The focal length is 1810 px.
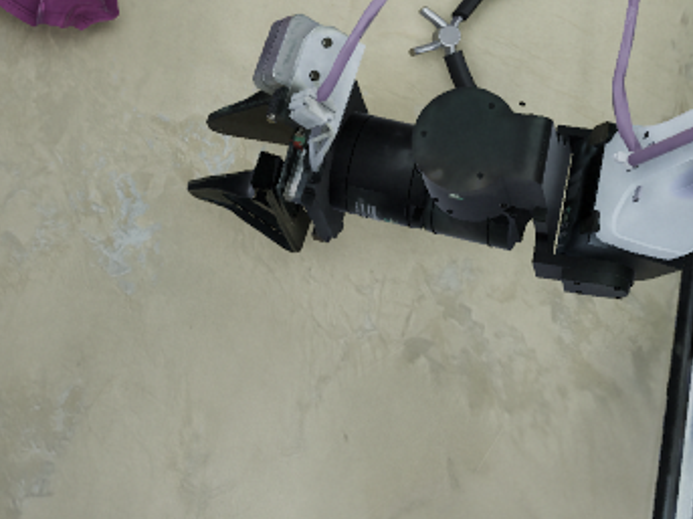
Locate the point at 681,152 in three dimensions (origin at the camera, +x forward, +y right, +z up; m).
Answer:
(0.868, 0.161, 0.051)

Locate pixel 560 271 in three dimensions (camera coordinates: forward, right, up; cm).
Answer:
(98.9, 11.7, -0.7)

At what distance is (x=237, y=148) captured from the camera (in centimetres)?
117.2

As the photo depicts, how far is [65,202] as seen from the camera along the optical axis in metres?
1.157

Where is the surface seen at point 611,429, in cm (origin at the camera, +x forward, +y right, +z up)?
(115.1, 16.8, -10.8)

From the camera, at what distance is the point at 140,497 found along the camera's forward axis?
3.683 feet

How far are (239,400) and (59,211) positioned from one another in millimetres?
168

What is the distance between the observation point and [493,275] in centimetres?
116.7

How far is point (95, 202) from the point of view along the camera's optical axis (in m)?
1.159

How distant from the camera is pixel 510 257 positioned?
1170mm

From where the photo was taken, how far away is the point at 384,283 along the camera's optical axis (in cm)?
116.1

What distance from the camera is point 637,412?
1155 millimetres

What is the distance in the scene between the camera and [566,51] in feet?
3.942
